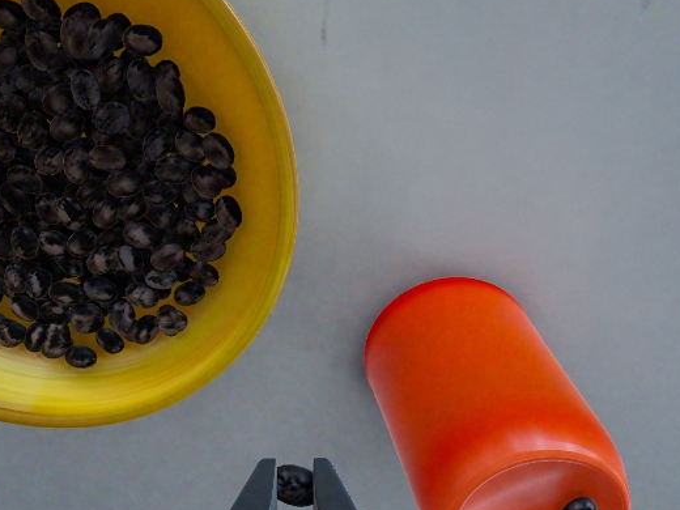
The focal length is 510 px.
the coffee bean @ 290,475 z distance from camera	0.10 m
the coffee beans @ 4,151 depth value	0.15 m
farther one between the surface at 369,426 and the surface at 0,11	the surface at 369,426
farther of the surface at 272,323 and the red cup @ 446,356	the surface at 272,323
closer one (the surface at 521,199, the surface at 399,446)	the surface at 399,446
depth to the surface at 355,4	0.17 m
